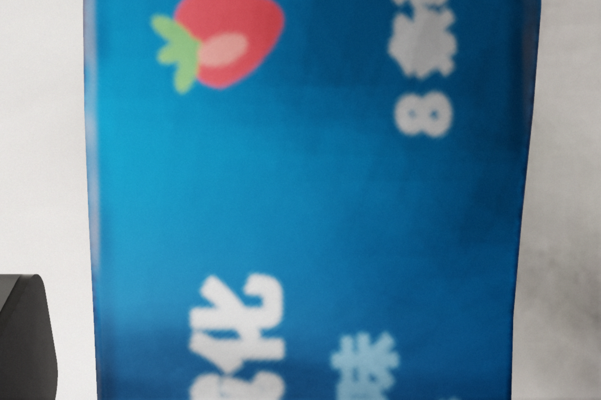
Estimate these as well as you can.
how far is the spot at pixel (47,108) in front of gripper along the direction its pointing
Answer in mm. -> 113
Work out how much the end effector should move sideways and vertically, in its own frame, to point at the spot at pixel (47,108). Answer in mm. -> left: 74 / down: 12
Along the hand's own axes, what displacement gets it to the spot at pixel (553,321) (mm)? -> right: 78 / down: 75 / forward: 94
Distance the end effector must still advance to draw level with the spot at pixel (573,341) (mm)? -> 91
